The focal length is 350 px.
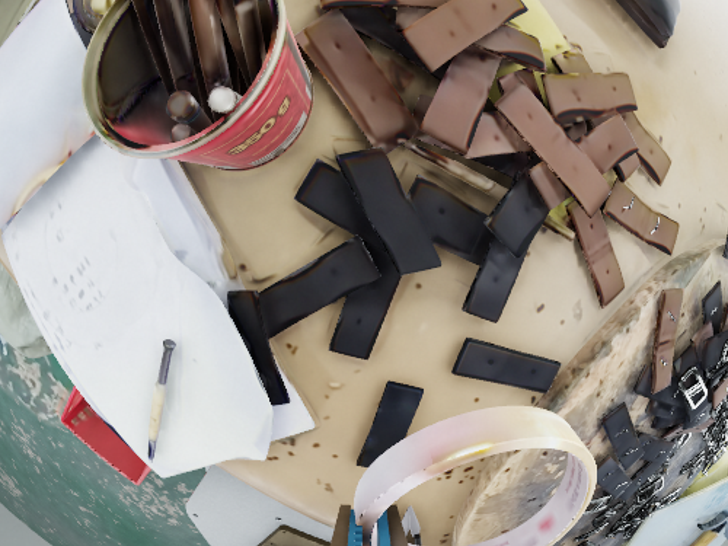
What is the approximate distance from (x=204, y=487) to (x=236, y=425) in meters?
0.554

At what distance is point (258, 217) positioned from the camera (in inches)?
5.90

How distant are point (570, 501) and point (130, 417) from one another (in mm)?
234

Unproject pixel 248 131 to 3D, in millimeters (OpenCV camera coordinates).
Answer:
(-34, -41, 92)

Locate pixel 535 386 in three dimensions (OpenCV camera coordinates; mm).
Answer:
(95, 62, 169)

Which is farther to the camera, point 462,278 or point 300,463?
point 300,463

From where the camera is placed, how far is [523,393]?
0.175 meters

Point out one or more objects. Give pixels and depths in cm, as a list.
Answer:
- black strap [357, 273]: 14.6 cm
- brown strap [663, 348]: 14.9 cm
- red tin can [108, 83]: 8.0 cm

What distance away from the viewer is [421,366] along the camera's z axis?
168 mm

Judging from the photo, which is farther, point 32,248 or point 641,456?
point 641,456

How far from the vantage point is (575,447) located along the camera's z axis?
8.1 centimetres

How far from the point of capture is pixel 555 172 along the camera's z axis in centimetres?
12.2

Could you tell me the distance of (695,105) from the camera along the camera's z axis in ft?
0.451

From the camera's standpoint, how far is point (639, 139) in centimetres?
13.9

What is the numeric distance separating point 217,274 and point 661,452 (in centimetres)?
32.0

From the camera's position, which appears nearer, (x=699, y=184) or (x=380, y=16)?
(x=380, y=16)

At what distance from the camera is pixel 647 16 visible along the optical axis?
0.371 ft

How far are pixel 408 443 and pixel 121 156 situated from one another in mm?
168
